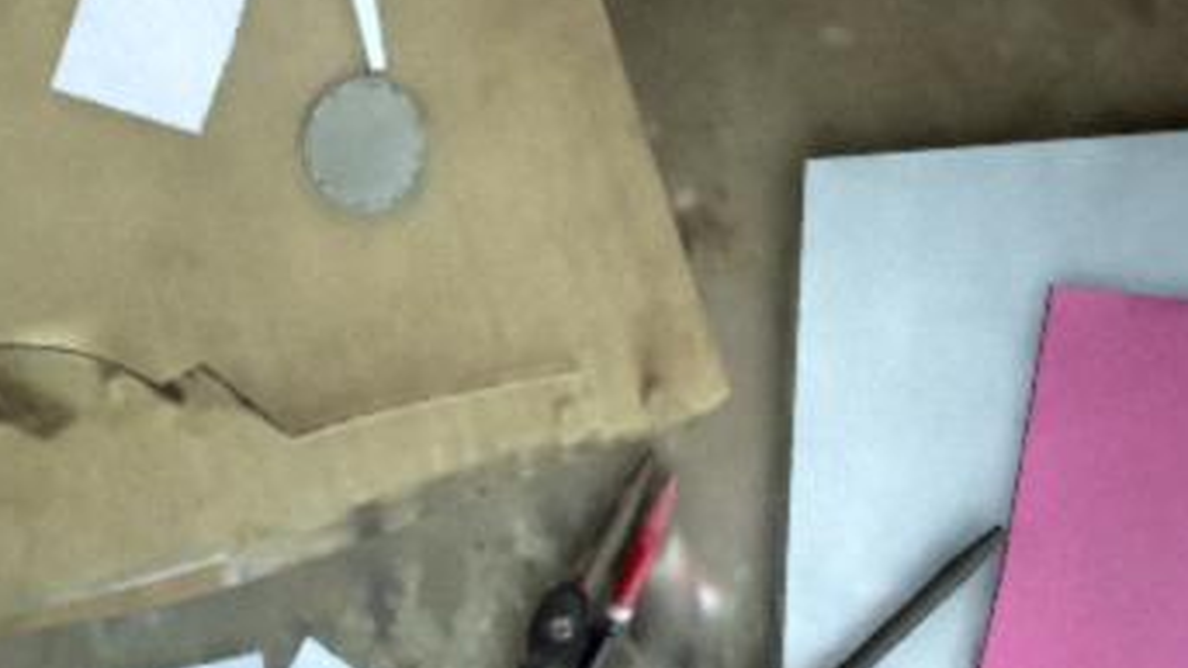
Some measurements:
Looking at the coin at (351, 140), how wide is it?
2.4 centimeters
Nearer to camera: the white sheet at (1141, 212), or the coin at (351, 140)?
The coin
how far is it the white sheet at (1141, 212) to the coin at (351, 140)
18.1 centimeters
